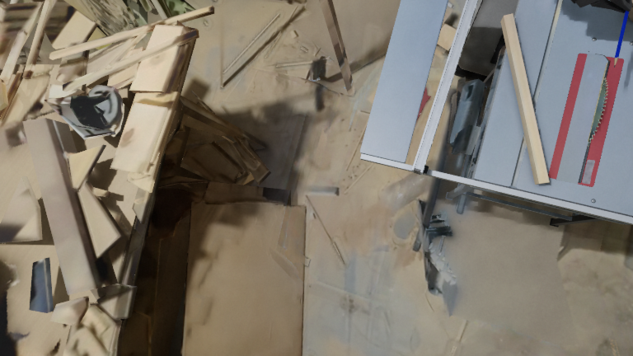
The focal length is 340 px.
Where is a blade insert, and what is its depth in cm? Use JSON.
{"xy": [573, 146], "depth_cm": 85.1}
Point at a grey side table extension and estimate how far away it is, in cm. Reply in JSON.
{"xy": [410, 41], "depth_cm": 98.4}
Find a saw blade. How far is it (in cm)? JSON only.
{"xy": [597, 114], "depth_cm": 84.0}
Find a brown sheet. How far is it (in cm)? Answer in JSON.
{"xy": [250, 267], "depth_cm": 163.1}
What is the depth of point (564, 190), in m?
0.846
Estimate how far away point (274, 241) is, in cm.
174.2
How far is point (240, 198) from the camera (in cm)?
161.2
